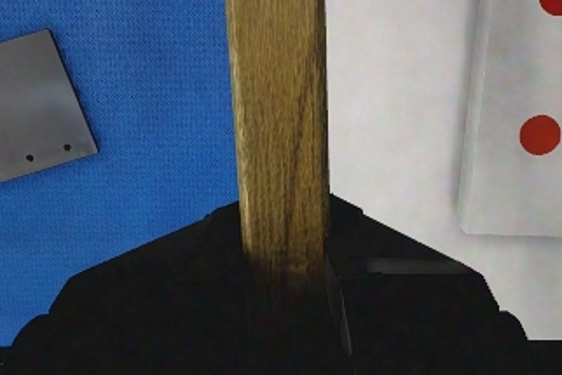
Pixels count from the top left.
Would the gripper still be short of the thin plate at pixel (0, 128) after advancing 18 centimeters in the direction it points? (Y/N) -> N.
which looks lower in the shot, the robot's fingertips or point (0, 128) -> In the shot, the robot's fingertips appear lower than point (0, 128).
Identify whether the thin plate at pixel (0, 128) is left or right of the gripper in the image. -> Looks like left.
